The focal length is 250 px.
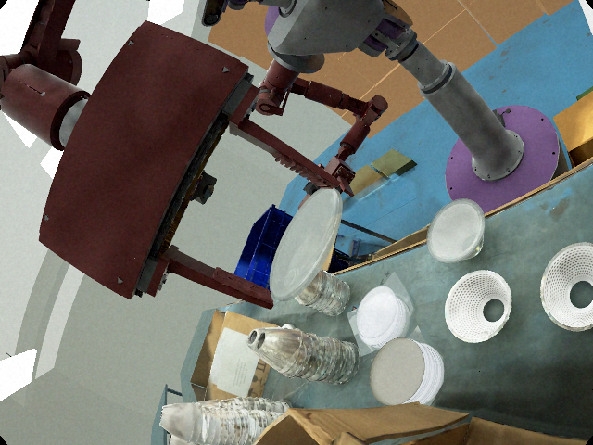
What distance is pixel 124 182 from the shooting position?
4.66 inches

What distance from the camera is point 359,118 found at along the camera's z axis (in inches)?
35.58

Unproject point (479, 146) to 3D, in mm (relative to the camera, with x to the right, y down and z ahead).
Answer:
(630, -260, 679)

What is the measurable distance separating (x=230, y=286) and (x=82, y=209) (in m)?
0.11

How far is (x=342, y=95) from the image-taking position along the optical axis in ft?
2.72

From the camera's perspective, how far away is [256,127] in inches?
5.66

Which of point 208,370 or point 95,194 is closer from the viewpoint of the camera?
point 95,194

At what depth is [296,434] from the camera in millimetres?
167

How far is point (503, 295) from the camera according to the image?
0.638ft

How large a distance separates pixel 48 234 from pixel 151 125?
0.10 m

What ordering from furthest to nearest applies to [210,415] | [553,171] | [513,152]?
1. [513,152]
2. [553,171]
3. [210,415]

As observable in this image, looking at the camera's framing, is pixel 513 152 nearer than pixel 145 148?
No

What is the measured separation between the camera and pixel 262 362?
58.0cm

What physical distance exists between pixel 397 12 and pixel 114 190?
2.440 ft

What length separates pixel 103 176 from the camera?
0.11 m

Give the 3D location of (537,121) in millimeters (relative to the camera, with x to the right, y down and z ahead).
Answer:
(914, -381, 581)

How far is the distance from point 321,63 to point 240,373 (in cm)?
86.4

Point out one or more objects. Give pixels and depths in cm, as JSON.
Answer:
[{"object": "disc", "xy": [400, 375], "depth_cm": 23.6}, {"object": "translucent plastic lid", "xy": [297, 271], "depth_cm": 15.0}]
